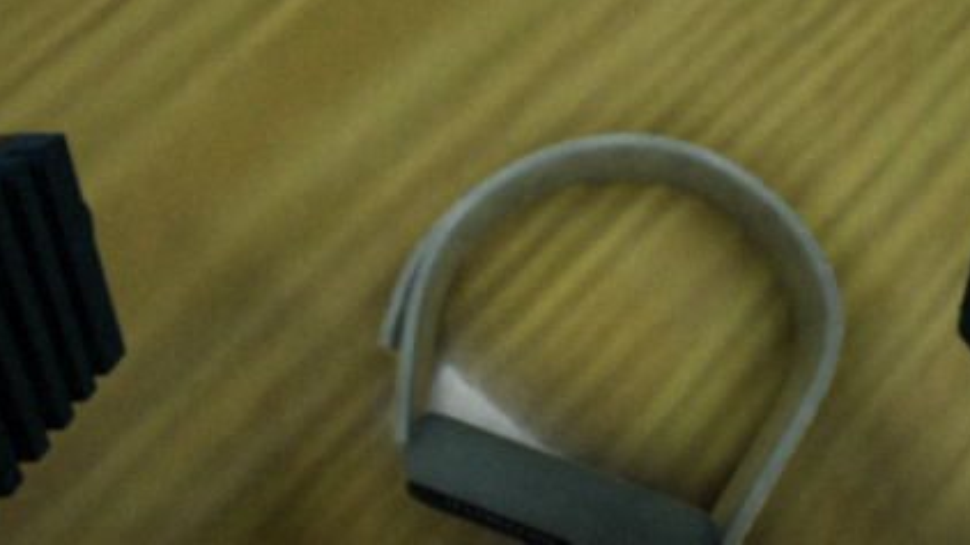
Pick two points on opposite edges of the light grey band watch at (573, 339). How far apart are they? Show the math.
Actual span ≈ 6.9 cm
Edge pixels: (379, 339), (840, 339)
Span in pixels = 840 - 379 = 461 px
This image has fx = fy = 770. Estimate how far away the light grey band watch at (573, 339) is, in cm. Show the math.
Depth = focal length · actual span / span in pixels = 770 · 6.9 / 461 = 11.5 cm
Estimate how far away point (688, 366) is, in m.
0.131
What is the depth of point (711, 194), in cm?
13.4
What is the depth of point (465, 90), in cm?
14.7
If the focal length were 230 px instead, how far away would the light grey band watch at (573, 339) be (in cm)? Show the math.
Depth = focal length · actual span / span in pixels = 230 · 6.9 / 461 = 3.4 cm
